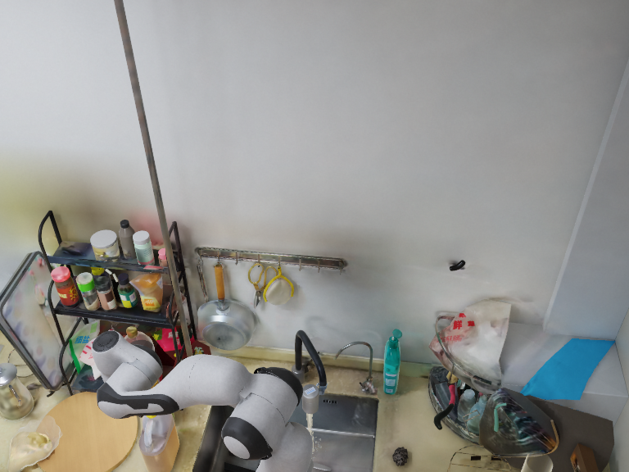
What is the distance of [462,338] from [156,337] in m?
0.99

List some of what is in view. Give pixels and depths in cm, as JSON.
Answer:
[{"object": "blue cloth", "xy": [570, 375], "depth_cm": 198.0}, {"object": "metal pole", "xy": [157, 198], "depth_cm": 181.0}, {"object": "pale green bottle", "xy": [139, 244], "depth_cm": 198.8}, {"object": "seasoning jar", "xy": [109, 295], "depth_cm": 210.6}, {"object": "steel hook rail", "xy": [239, 256], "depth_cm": 211.7}, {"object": "aluminium saucepan", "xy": [228, 318], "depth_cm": 221.4}]

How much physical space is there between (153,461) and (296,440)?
758 millimetres

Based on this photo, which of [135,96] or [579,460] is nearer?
[135,96]

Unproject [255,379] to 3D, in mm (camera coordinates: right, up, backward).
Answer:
(-130, -315, -1490)

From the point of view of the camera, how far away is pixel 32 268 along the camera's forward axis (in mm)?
2161

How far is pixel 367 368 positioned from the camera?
238.5 centimetres

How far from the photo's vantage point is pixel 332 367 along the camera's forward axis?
2.41 m

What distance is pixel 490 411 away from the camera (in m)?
1.99

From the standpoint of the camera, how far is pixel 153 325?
2.10 m

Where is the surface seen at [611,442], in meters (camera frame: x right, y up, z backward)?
(0.837, -0.583, -1.920)

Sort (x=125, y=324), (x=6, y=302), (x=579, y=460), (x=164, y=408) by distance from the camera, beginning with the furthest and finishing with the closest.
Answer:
(x=125, y=324) > (x=6, y=302) > (x=579, y=460) > (x=164, y=408)

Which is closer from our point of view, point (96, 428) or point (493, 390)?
point (493, 390)

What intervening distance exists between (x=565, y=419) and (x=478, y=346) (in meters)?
0.31

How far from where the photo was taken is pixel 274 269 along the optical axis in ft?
6.95

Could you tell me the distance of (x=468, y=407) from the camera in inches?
85.41

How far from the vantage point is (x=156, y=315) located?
212.0 cm

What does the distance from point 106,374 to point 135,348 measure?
0.357 ft
